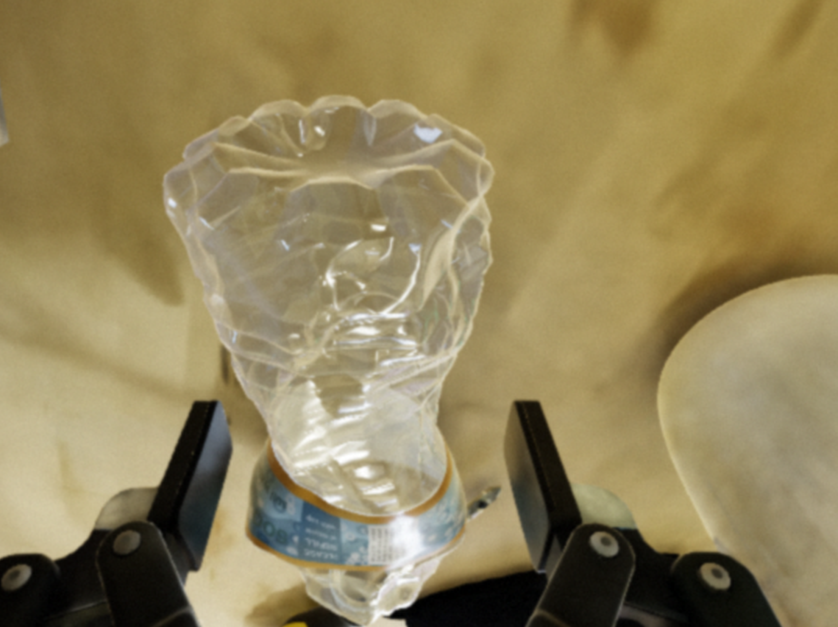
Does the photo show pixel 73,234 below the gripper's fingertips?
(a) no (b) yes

a

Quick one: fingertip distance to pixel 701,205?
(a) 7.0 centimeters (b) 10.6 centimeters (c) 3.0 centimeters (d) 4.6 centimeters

b

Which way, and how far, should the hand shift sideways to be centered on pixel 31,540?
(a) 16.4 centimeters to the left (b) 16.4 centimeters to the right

a

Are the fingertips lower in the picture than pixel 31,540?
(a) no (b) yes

a

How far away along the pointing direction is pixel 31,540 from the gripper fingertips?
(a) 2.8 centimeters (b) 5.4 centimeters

a

